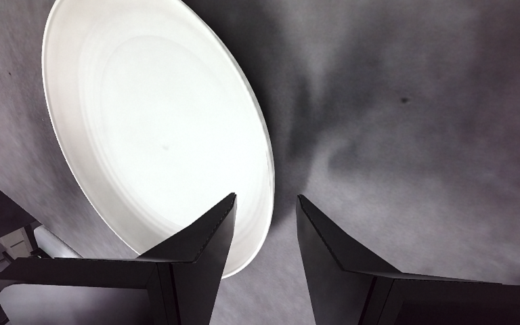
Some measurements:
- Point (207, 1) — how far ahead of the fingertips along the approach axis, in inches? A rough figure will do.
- 2 in in the pointing direction.
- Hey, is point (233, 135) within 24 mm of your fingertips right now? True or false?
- False
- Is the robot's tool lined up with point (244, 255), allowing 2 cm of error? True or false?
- False
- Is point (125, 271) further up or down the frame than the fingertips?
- In the frame, point (125, 271) appears further down.
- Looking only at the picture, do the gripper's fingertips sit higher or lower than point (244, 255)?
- In the picture, the gripper's fingertips appear higher than point (244, 255).
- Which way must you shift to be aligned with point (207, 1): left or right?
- The answer is left.
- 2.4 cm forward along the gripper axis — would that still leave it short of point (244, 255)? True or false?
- False
